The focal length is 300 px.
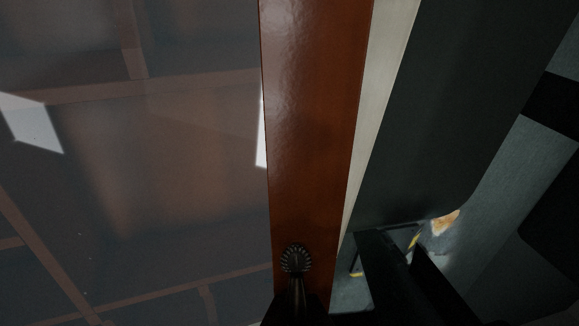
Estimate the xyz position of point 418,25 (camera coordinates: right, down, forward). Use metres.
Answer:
(0.151, -0.161, 0.351)

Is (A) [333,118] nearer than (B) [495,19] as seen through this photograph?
Yes

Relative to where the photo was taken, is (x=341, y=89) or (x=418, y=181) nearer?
(x=341, y=89)

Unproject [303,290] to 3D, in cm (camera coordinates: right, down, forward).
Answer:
(0.5, 4.3, 10.3)

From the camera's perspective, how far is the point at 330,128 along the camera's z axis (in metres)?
0.07

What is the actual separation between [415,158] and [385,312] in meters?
0.24

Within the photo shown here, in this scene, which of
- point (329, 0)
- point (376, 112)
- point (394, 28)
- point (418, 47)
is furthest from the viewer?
point (418, 47)

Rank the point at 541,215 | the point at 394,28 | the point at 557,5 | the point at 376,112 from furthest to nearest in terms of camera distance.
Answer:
1. the point at 541,215
2. the point at 557,5
3. the point at 376,112
4. the point at 394,28

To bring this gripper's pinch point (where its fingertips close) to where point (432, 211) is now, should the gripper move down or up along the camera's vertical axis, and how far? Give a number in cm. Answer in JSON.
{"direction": "down", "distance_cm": 4.5}

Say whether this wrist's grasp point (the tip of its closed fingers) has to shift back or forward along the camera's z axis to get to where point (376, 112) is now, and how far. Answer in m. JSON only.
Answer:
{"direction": "forward", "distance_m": 0.102}

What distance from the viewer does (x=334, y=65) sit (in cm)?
6.3

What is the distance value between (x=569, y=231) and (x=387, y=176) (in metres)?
0.29

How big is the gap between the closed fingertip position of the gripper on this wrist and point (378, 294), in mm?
406

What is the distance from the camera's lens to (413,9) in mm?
178

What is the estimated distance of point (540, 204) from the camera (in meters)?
0.50

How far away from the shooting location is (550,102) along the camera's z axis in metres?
0.51

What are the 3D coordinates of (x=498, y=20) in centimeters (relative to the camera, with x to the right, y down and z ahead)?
(26.5, -18.0, 38.1)

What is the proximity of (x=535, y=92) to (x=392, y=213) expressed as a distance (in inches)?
12.88

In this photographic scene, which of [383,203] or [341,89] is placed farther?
[383,203]

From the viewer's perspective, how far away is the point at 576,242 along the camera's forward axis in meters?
0.46

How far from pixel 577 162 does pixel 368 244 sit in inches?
13.13

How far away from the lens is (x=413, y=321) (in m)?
0.44

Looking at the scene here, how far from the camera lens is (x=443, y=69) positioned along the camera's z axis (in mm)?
398

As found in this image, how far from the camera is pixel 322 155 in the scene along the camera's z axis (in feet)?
0.25

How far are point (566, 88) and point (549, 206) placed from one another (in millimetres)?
193

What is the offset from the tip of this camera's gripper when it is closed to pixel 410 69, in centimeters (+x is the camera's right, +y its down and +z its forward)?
(15.1, -17.0, 27.1)

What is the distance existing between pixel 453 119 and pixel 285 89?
0.47 meters
